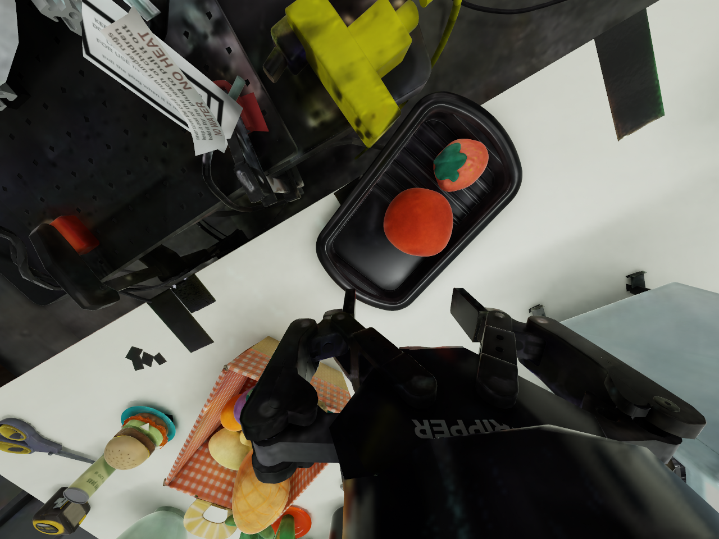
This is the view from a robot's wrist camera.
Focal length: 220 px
will need to grip the red round fruit seen at [418, 215], how wide is it
A. 43 mm
B. 131 mm
C. 229 mm
D. 75 mm
Answer: D
Determine whether the light red fruit seen at [458, 155] or the toy hamburger seen at [117, 454] is closer to the camera.
A. the light red fruit
B. the toy hamburger
Answer: A
Looking at this photo, what's the depth of the red round fruit seen at [418, 215]?
A. 129 mm
B. 384 mm
C. 223 mm
D. 75 mm
Answer: C
